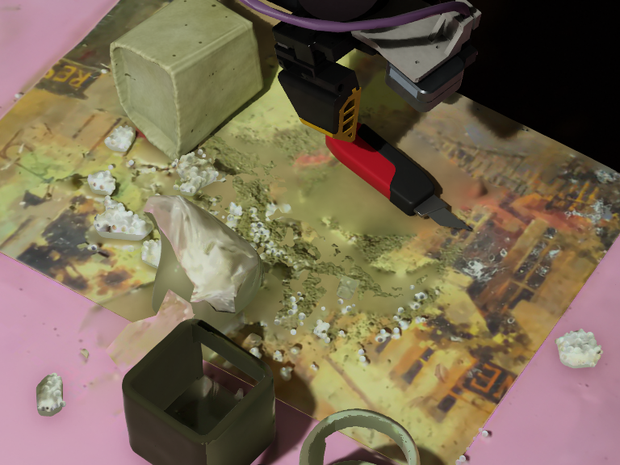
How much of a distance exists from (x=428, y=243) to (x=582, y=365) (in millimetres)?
152

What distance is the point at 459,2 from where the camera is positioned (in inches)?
54.81

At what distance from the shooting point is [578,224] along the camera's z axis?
155.9 centimetres

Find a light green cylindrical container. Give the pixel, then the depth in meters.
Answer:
(370, 419), 1.372 meters

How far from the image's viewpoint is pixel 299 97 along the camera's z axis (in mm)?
1492

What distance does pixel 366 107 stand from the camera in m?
1.63

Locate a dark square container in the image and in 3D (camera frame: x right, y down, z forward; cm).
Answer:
[178, 391], at (-9.0, 11.0, 145.3)

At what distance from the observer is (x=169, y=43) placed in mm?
1550

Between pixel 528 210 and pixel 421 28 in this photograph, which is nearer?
pixel 421 28

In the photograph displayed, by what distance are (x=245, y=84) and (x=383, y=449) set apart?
32.4 cm

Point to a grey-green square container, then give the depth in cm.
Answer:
[182,72], 153.4 cm

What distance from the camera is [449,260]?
153.7 centimetres

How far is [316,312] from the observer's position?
1507 mm

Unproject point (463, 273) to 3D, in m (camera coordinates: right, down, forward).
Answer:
(0.111, 0.030, 1.530)

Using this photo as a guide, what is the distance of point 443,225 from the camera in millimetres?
1546

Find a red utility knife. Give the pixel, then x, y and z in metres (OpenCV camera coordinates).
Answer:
(389,169), at (0.059, -0.046, 1.568)

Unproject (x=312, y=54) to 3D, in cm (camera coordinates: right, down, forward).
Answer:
(0.1, -12.3, 145.7)

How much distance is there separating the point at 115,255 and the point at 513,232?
292 millimetres

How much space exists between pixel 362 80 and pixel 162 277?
0.27 m

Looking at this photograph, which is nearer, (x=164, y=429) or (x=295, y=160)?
(x=164, y=429)
